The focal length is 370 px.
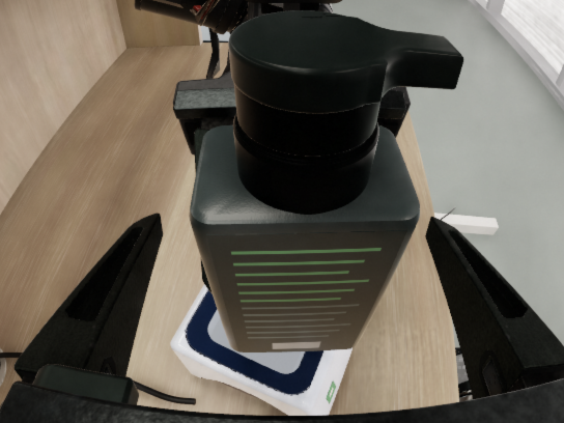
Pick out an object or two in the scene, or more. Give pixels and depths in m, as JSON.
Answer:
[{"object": "dark grey bottle", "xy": [355, 259], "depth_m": 0.099}]

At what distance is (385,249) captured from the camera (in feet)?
0.313

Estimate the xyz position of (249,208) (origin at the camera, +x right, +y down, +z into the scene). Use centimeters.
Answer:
(-0.8, -0.1, 8.9)

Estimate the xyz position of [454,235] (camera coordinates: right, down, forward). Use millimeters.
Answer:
(61, 9, 120)

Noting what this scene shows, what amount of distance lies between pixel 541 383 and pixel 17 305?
38.4 centimetres

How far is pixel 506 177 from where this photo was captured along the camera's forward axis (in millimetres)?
1451

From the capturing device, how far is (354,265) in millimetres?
101

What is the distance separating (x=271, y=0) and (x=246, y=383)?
0.201 metres

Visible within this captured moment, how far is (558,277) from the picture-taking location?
112.0cm

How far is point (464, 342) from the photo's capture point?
0.095m

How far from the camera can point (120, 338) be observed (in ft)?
0.283

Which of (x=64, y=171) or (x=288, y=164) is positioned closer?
(x=288, y=164)

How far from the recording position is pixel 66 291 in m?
0.296

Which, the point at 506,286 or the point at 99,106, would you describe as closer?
the point at 506,286

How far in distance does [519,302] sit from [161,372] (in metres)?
0.254

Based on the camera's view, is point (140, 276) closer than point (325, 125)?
No

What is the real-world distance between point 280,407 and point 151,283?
0.518 feet

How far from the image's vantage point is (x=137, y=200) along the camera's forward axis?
369 millimetres
